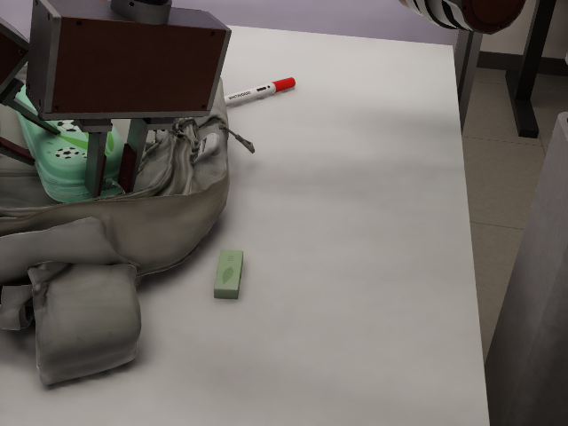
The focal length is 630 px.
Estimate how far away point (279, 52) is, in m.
1.04
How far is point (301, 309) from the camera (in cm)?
52.9
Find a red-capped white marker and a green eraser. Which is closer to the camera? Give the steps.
Red-capped white marker: at (252, 91), depth: about 87.0 cm
Green eraser: at (228, 264), depth: about 55.7 cm
Comparison: 55.7 < 87.0
Closer: green eraser
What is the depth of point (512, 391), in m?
0.55
